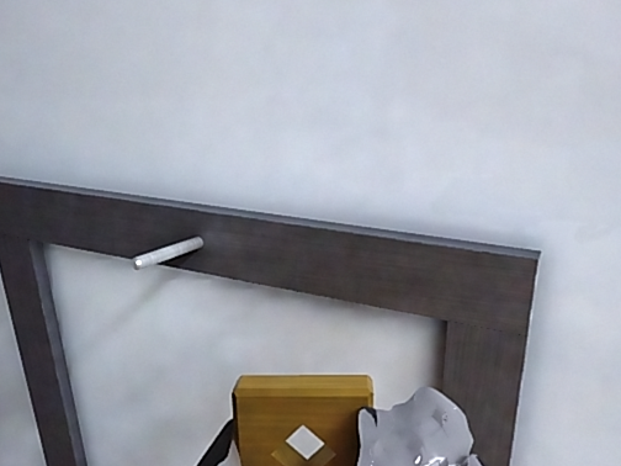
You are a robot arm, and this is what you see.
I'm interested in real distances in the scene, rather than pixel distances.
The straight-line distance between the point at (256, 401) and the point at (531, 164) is 0.144 m.
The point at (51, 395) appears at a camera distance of 0.354 m.
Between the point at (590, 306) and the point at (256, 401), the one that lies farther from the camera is the point at (590, 306).
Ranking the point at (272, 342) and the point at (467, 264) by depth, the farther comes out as the point at (272, 342).
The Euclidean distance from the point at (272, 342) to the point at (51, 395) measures 0.168 m.
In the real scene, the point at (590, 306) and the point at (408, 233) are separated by 0.072 m, point to point.
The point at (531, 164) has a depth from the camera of 0.197 m.
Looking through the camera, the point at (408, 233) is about 0.222 m away.
